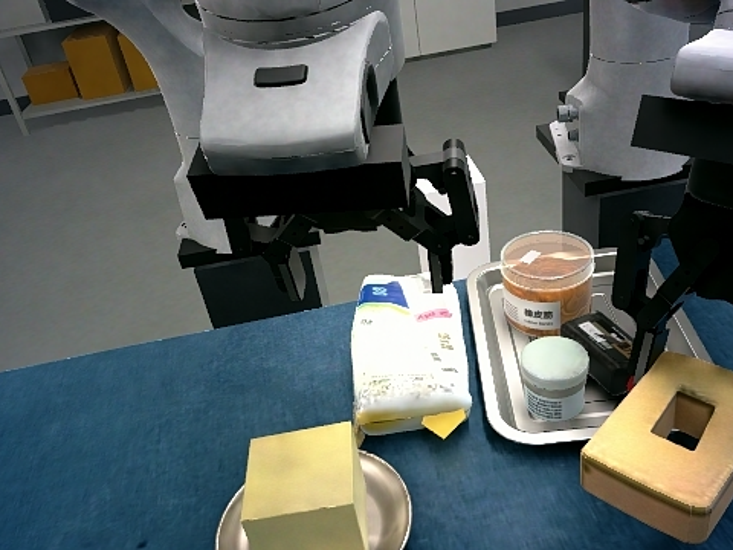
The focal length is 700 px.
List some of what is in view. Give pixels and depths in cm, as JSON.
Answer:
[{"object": "small white jar", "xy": [547, 401], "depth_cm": 53.3}]

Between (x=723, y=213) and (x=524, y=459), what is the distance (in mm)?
242

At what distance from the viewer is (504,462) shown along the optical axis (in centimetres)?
52.4

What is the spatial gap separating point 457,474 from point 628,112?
50.6cm

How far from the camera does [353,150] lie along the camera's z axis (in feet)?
0.872

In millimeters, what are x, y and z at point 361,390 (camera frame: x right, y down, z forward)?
(-4, 90, 548)

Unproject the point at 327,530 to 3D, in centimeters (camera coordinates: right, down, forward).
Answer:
(-2.4, 16.1, 44.0)

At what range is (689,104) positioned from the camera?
0.316 m

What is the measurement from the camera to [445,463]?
53.2 centimetres

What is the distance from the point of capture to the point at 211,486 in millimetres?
552

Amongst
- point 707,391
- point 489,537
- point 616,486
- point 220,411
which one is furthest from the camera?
point 220,411

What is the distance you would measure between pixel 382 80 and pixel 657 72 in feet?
1.957

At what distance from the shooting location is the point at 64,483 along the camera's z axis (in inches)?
22.87

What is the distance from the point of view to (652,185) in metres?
0.848

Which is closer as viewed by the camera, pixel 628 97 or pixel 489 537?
pixel 489 537

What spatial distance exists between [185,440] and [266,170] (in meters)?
0.390

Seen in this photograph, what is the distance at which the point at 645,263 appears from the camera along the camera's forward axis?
1.379 feet

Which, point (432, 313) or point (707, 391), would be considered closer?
point (707, 391)
